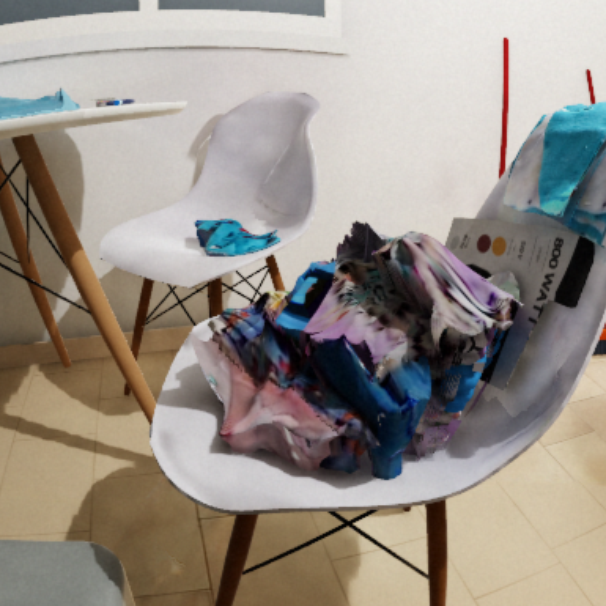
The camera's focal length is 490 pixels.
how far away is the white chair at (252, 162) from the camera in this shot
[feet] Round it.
4 feet.
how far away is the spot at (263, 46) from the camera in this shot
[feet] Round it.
4 feet.
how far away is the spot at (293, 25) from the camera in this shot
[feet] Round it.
4 feet.
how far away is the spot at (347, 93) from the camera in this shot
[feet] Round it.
5 feet.
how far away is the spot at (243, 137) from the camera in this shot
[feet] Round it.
4 feet.
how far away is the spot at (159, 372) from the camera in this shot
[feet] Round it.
5 feet.
